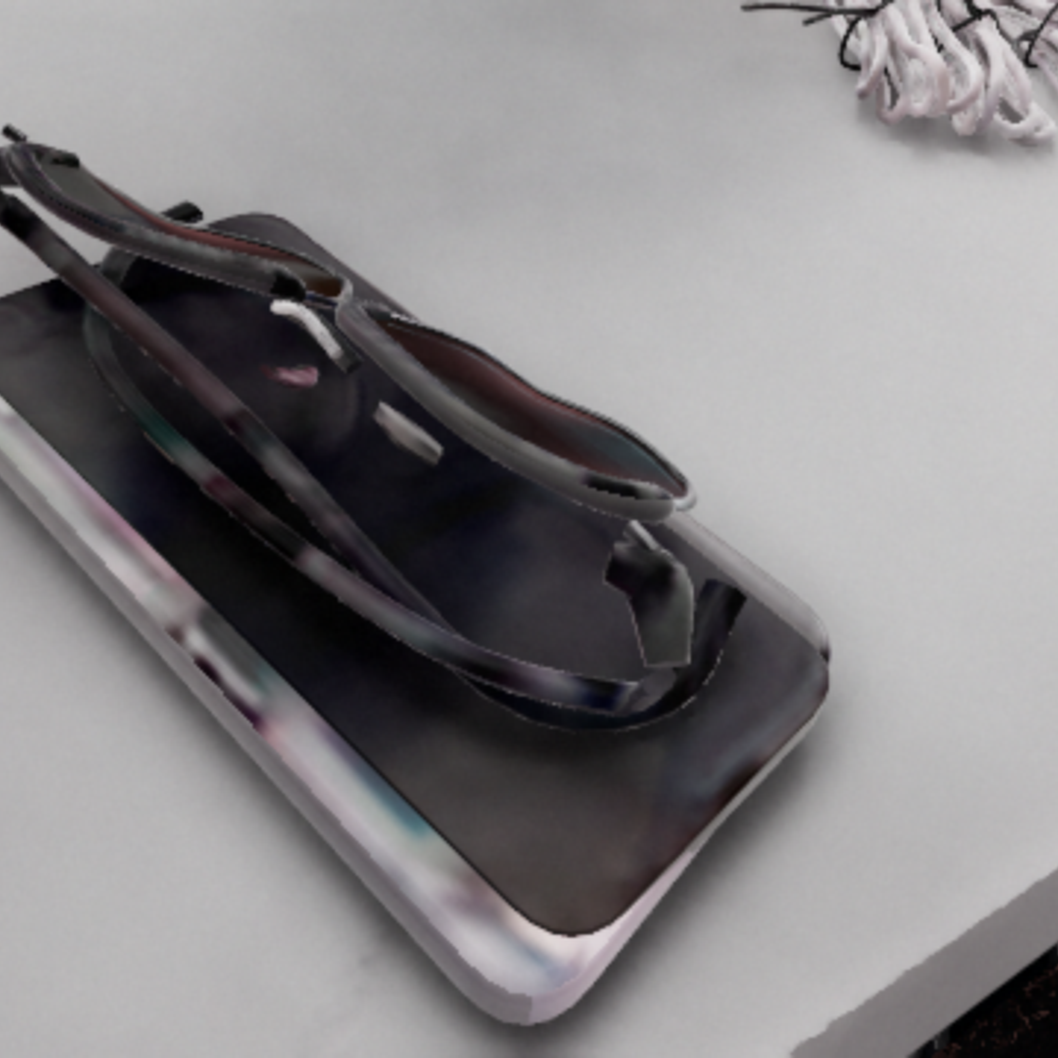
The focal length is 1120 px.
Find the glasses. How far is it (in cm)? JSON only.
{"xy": [448, 368], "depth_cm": 15.3}
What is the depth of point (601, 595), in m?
0.163
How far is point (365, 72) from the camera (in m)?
0.280
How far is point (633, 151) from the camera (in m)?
0.274
